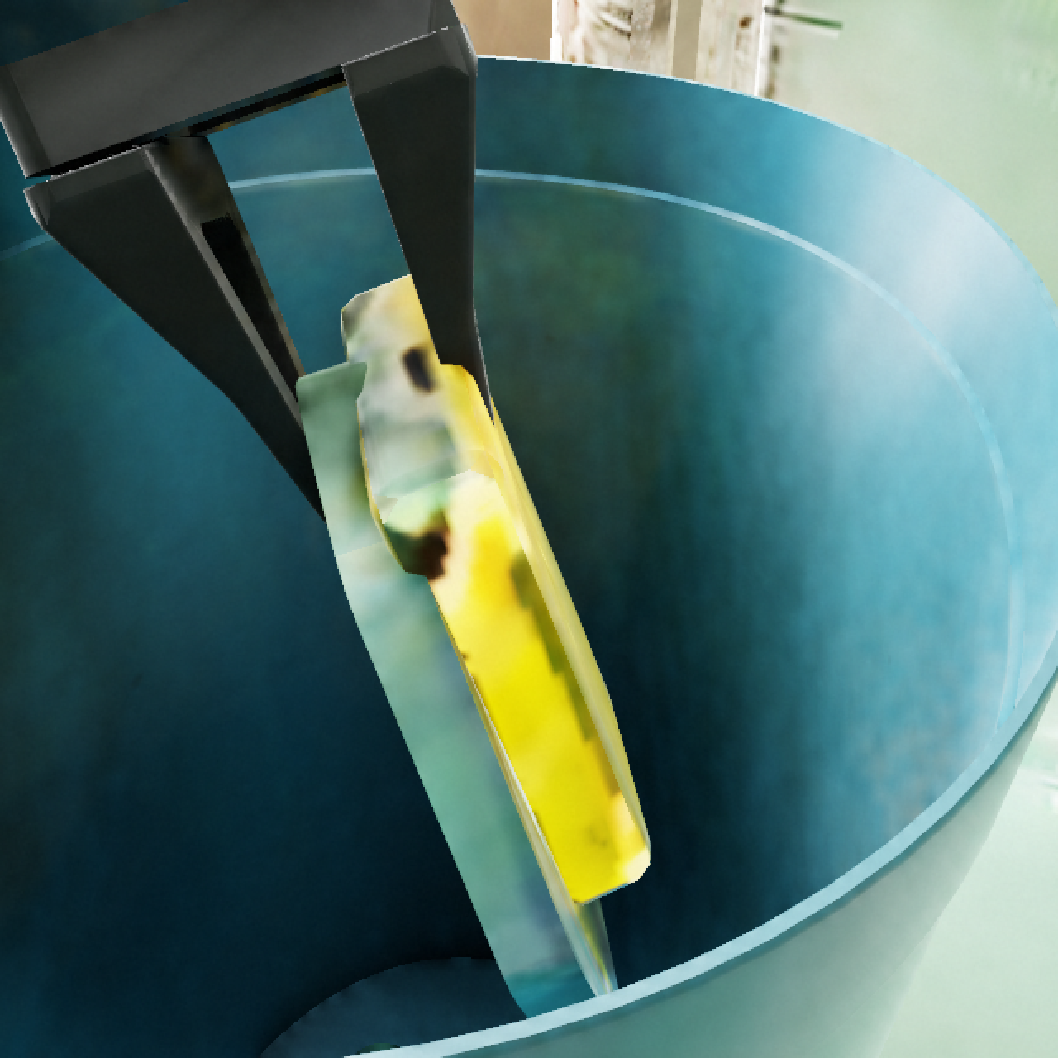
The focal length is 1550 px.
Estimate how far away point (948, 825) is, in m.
0.152
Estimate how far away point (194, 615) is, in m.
0.385
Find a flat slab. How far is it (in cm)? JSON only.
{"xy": [576, 966], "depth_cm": 27.5}
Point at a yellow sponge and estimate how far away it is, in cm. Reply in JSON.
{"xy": [503, 592], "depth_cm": 25.7}
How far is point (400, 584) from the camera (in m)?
0.250
